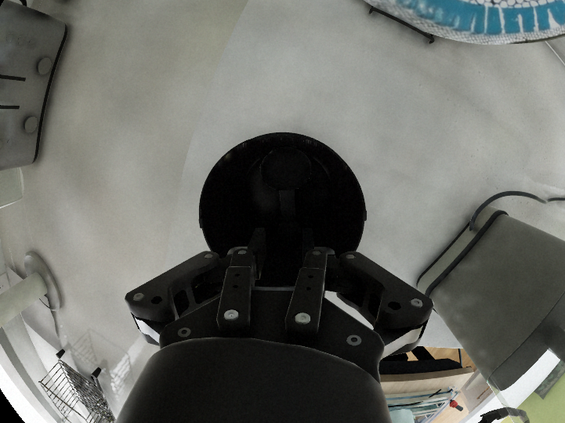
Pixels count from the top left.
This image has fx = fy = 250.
Tell me whether the wire plate stand at pixel x=425, y=34 sits left of the fingers.
Answer: No.
How much further along its pointing direction must the tool tip go to reach the level of the wire plate stand at pixel x=425, y=34? Round it.
Answer: About 11 cm.
Where is the wire plate stand at pixel x=425, y=34 vertically relative to where my hand is pointing, in the wrist camera image? Round it.
Answer: Up: 21 cm.
Is the spot at pixel x=375, y=184 located on the left relative to the gripper in this image?
Answer: No.
Check whether the spot at pixel x=402, y=222 lies right of the TCP.
Answer: Yes.
Give the distance from the end effector fingertips to the spot at pixel x=294, y=219. Round it.
Answer: About 10 cm.
